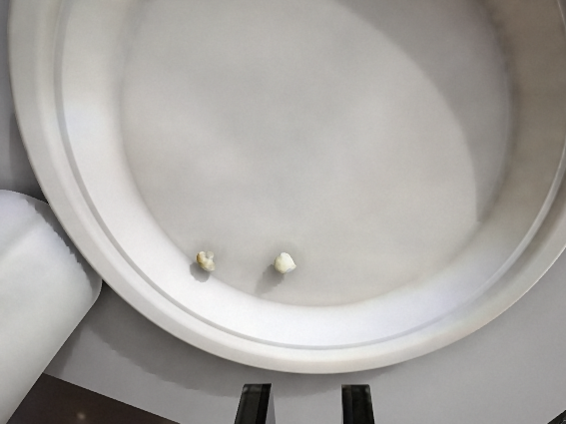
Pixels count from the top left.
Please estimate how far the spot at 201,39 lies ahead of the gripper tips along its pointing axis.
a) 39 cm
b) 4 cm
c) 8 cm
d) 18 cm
c
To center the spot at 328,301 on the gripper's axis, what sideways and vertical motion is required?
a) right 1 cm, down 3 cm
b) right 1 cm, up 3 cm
a
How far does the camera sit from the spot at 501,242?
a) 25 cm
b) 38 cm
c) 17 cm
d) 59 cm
c
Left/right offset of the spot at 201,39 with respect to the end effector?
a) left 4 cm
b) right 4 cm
a
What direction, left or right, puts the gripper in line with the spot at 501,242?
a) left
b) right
b
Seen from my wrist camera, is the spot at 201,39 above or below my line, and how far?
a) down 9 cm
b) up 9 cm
b
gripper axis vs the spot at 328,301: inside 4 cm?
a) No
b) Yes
b
